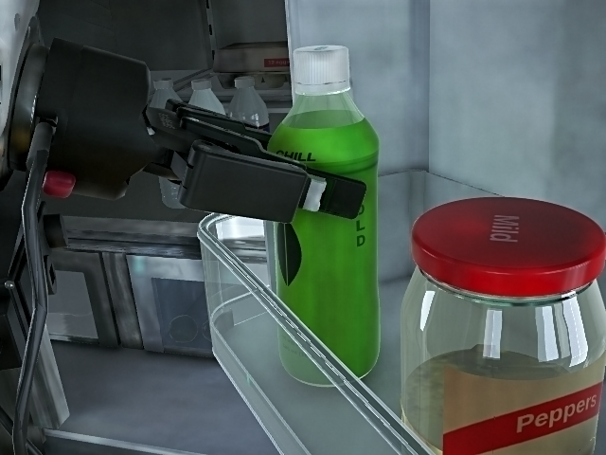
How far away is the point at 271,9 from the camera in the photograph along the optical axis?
1.18m

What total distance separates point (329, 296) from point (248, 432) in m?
0.52

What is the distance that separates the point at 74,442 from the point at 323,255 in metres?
0.64

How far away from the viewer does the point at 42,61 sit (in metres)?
0.30

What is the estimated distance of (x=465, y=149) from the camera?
0.46 m

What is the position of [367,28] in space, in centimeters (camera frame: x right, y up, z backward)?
(4.6, 14.0, -45.0)

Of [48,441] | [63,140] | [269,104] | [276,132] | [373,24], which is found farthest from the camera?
[269,104]

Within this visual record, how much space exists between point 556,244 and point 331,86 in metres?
0.16

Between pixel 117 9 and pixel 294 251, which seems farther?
pixel 117 9

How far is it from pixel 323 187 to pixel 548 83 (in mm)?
159

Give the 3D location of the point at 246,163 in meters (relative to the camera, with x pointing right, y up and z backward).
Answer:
(-0.026, 0.029, -0.291)

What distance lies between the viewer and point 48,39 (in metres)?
1.37

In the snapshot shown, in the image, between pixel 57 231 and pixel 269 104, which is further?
pixel 269 104

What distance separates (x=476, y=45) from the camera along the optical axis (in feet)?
1.38

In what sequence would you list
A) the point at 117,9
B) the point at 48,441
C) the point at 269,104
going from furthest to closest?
the point at 117,9 → the point at 269,104 → the point at 48,441

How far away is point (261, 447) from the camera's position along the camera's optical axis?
2.626 ft

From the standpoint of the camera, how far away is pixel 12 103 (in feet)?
0.94

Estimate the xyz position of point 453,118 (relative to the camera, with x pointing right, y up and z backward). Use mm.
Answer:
(108, 78, -457)

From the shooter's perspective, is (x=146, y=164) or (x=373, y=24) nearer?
(x=146, y=164)

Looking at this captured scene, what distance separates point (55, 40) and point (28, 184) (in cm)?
10.3

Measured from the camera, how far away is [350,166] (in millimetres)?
344

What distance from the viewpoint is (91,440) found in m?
0.84

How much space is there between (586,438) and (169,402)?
0.74 m
